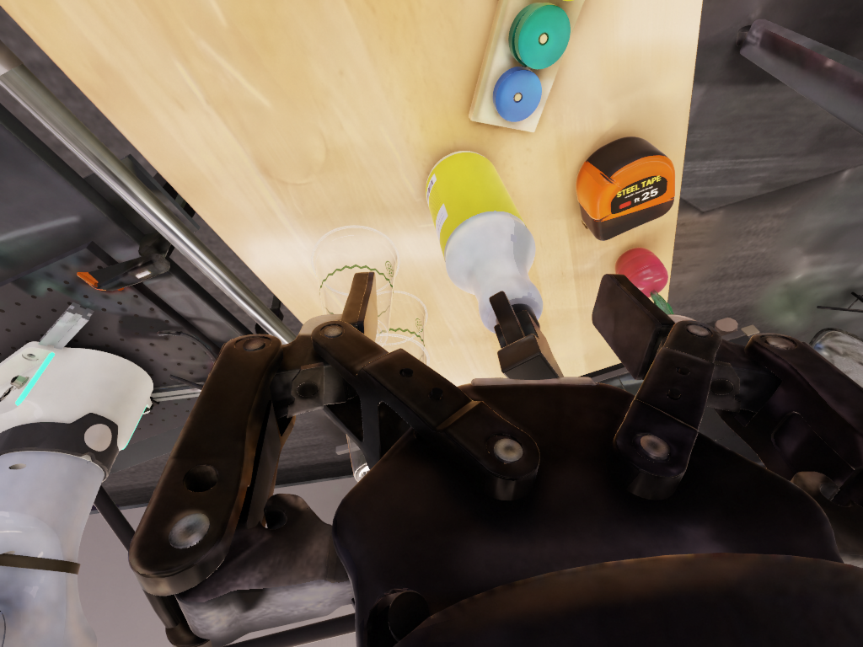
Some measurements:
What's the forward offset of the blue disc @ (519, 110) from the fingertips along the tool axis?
8.3 in along the approach axis.

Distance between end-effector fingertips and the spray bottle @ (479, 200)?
Roughly 5.9 in.

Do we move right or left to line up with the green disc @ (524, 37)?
I'm going with right.

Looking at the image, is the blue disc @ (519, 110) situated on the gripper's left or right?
For the blue disc @ (519, 110), it's right.

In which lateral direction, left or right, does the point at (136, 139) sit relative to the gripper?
Left, no doubt.

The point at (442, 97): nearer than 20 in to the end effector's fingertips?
yes

